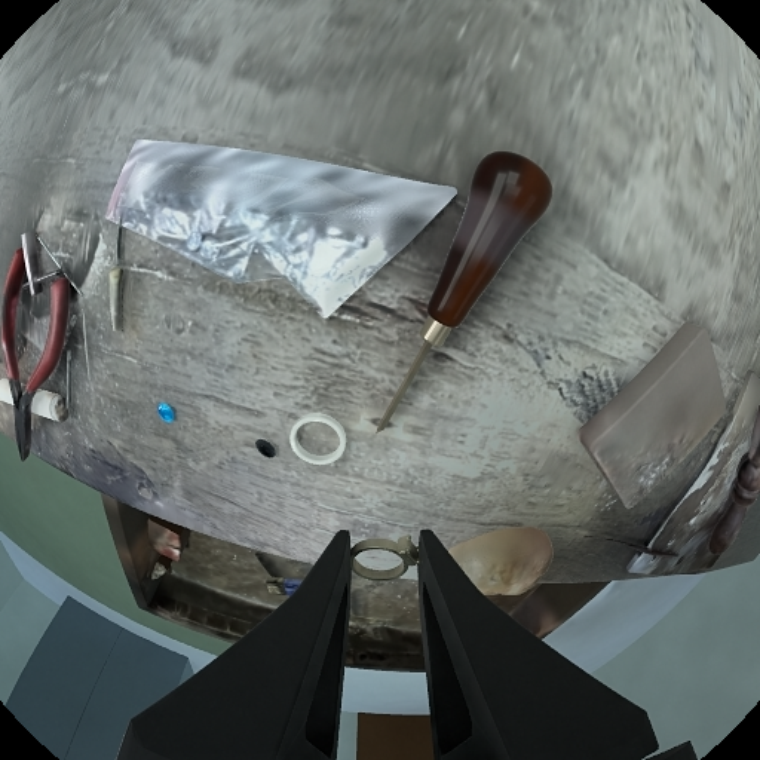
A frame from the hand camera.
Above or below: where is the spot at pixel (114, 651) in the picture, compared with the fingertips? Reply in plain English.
In the picture, the spot at pixel (114, 651) is below the fingertips.
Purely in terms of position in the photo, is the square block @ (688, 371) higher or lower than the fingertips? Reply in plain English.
In the photo, the square block @ (688, 371) appears higher than the fingertips.
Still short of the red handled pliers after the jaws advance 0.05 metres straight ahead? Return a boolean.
false
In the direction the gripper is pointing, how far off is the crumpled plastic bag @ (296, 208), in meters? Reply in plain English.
About 0.04 metres along the axis.
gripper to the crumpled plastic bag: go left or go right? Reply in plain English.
Left for the crumpled plastic bag.
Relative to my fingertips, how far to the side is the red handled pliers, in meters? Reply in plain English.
About 0.18 metres to the left, I think.
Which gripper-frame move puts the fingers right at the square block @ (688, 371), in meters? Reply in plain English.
0.13 metres to the right, 0.04 metres up and 0.03 metres forward to reach the square block.
